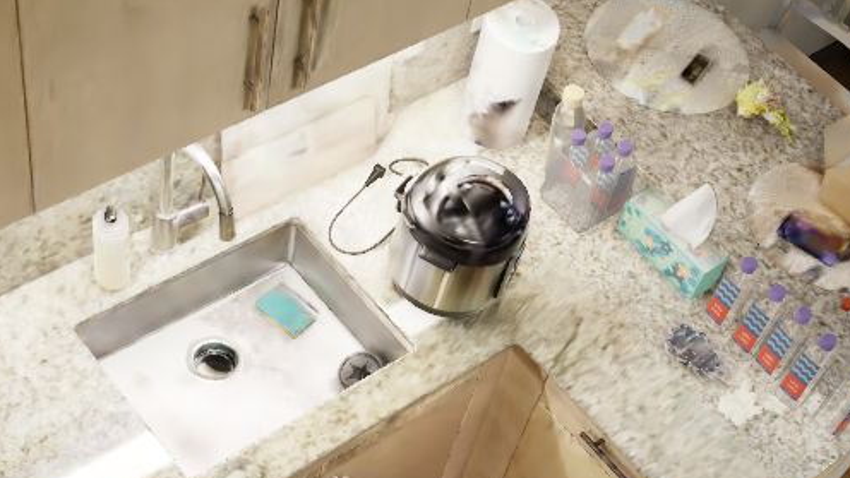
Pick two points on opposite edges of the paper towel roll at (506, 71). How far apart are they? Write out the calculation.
Actual size: about 15.2 cm
Edge pixels: (473, 60), (542, 83)
Size in pixels = sqrt((542 - 473)^2 + (83 - 60)^2) = 73 px
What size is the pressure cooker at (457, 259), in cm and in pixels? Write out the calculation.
Actual size: about 30.8 cm
Edge pixels: (456, 316), (461, 156)
Size in pixels = sqrt((461 - 456)^2 + (316 - 156)^2) = 160 px
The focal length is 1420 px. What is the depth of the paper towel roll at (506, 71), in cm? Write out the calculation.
Distance from the camera = focal length * actual size / size in pixels = 1420 * 15.2 / 73 = 295.7 cm
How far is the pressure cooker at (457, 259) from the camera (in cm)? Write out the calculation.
Distance from the camera = focal length * actual size / size in pixels = 1420 * 30.8 / 160 = 273.4 cm
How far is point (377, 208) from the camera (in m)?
2.932
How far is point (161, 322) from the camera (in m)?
2.836
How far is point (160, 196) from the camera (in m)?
2.654
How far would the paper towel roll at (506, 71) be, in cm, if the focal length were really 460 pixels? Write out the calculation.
Distance from the camera = focal length * actual size / size in pixels = 460 * 15.2 / 73 = 95.8 cm
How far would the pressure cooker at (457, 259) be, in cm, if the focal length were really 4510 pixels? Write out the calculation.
Distance from the camera = focal length * actual size / size in pixels = 4510 * 30.8 / 160 = 868.2 cm
